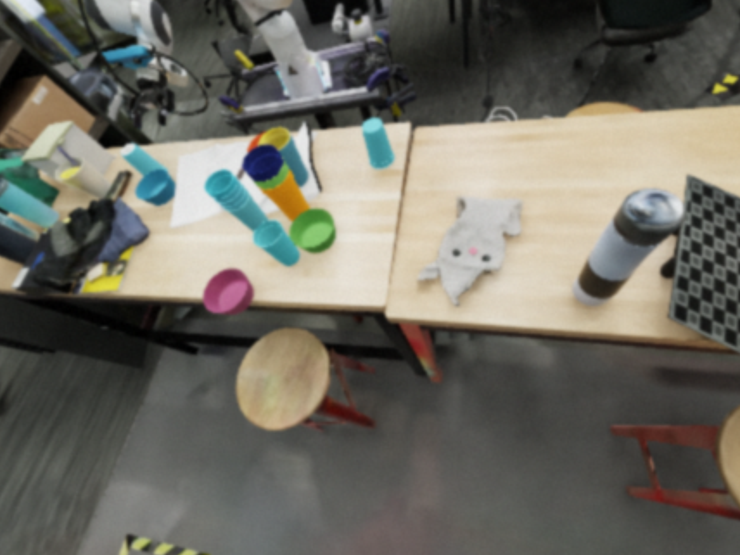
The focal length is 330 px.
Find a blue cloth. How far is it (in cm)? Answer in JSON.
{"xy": [135, 229], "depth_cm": 98.1}
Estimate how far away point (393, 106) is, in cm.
120.1
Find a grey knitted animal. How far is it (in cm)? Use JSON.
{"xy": [464, 246], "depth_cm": 75.8}
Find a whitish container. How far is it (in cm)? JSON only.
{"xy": [75, 140], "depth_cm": 110.3}
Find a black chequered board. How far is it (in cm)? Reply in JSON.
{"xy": [735, 267], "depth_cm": 61.3}
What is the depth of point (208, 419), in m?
1.81
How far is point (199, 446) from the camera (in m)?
1.76
